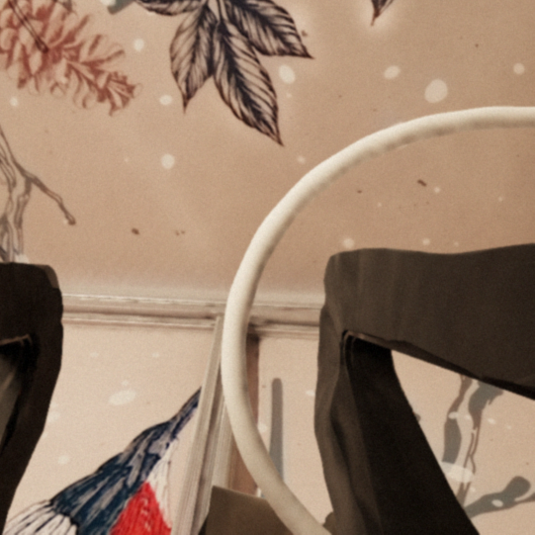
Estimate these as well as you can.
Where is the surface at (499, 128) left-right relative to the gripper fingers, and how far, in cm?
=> right: 4.8cm
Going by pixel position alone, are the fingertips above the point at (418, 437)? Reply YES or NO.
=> YES
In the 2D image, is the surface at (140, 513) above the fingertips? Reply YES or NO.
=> NO
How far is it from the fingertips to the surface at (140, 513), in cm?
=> 44.7cm
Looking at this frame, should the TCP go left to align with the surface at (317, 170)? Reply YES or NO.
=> NO
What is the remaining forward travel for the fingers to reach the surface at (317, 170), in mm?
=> 6mm
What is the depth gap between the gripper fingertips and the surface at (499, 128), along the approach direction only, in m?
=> 0.012m
